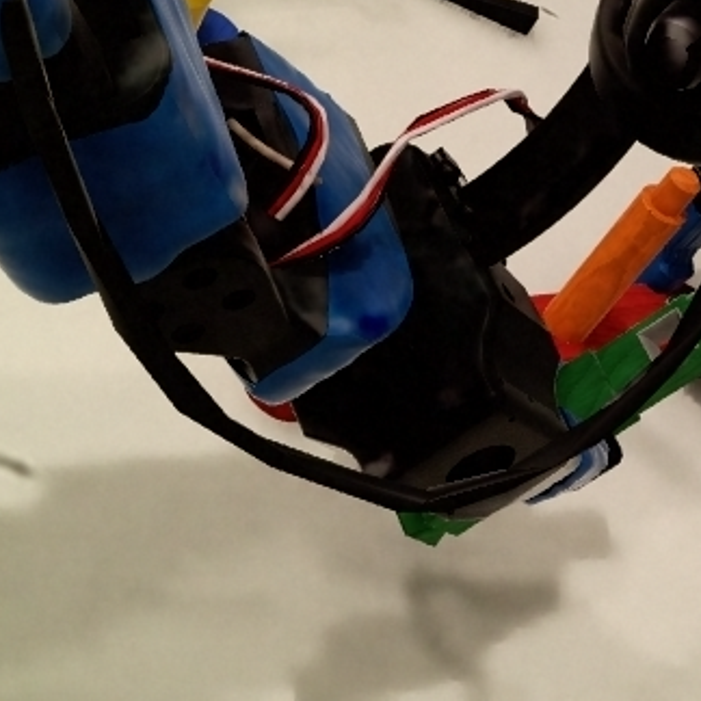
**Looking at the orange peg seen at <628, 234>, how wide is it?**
Something like 1.5cm.

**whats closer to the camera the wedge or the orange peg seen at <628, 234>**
The orange peg sits closer.

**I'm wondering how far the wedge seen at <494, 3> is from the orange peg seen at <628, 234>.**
Roughly 17.2cm.

